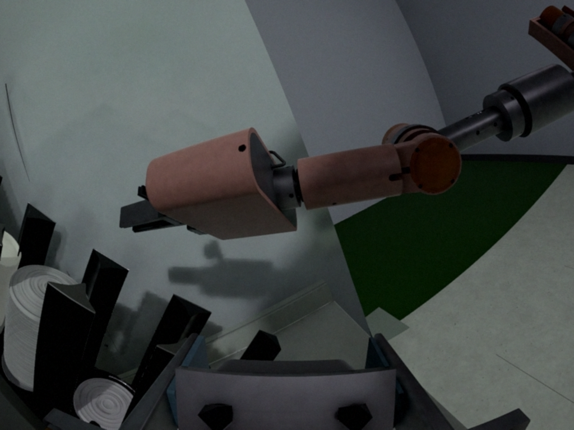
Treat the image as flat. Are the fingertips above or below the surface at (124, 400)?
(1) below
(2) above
(2)
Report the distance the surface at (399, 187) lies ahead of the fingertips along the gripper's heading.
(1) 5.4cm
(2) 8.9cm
(2)
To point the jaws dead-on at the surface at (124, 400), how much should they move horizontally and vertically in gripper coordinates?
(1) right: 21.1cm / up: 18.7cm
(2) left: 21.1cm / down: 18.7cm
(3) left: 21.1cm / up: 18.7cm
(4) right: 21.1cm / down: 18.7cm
(2)
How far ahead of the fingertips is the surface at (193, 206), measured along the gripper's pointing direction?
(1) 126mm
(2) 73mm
(2)
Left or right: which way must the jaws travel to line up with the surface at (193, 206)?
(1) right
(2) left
(2)
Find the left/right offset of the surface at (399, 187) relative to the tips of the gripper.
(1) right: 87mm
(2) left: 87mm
(1)
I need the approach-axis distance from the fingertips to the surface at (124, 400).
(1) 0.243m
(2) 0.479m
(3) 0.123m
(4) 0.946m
(3)
